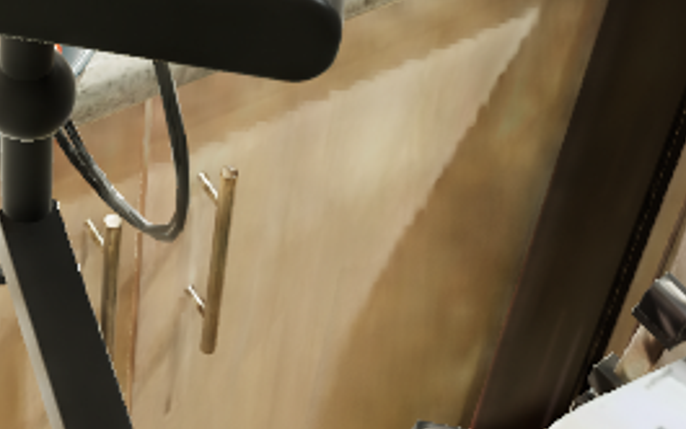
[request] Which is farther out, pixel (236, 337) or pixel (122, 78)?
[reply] Pixel (236, 337).
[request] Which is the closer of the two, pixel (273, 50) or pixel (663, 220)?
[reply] Pixel (273, 50).
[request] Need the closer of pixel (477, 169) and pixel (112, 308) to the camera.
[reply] Pixel (112, 308).
